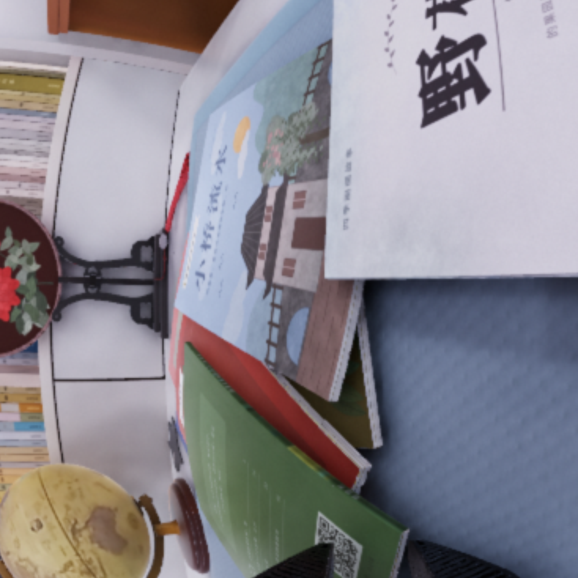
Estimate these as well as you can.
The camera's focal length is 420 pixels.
(1) How far is the spot at x=311, y=181 in front of your fingers, counting only the direction they point?
Solution: 4.1 cm
(2) With depth held fixed, what translation aligns the gripper with the yellow globe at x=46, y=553?
Solution: 32.0 cm to the left, 18.4 cm down
(3) Seen from my wrist camera, is the spot at x=311, y=181 above or below my line, and how far?
Solution: 15.4 cm up
(4) Which way should the end effector shift to line up with the spot at x=311, y=181, left or right?
Solution: left
